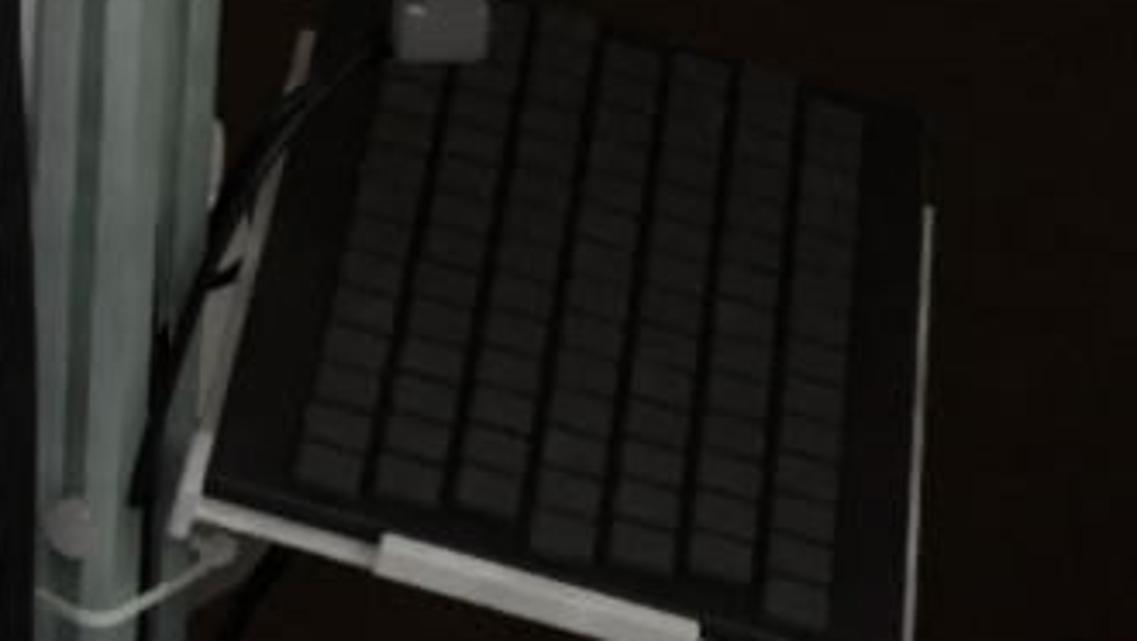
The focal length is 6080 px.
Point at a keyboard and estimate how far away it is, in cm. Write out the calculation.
Position in the image: (480, 273)
Endpoints: (246, 241), (922, 409)
Size in pixels = √((922 - 246)² + (409 - 241)²) = 697 px
True size ≈ 17.5 cm
Distance = focal length · true size / size in pixels = 6080 · 17.5 / 697 = 152.7 cm
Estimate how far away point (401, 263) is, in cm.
152.8
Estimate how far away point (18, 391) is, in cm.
141.3
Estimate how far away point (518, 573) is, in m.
1.419
